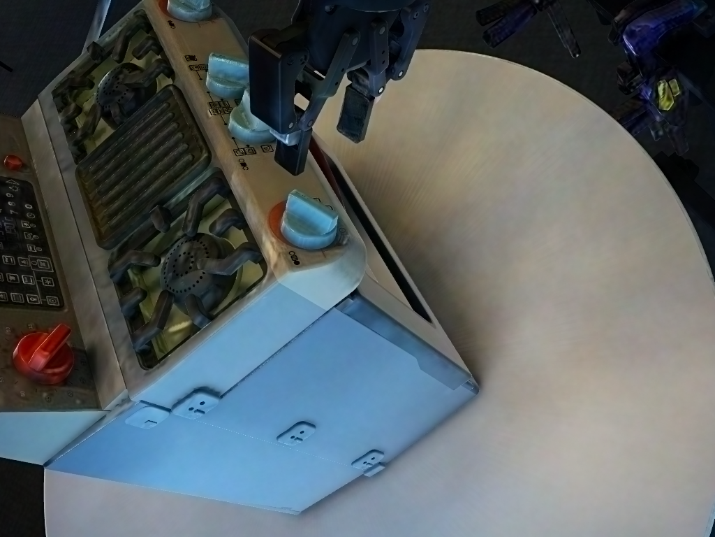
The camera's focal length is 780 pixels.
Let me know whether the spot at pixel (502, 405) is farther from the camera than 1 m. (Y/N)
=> N
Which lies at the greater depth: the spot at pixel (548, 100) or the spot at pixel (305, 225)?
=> The spot at pixel (548, 100)
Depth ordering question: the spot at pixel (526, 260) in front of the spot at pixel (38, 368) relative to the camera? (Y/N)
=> N
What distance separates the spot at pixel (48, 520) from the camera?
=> Approximately 1.084 m
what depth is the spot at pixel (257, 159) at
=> Approximately 0.611 m
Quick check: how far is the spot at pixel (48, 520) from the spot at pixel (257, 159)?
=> Approximately 0.730 m
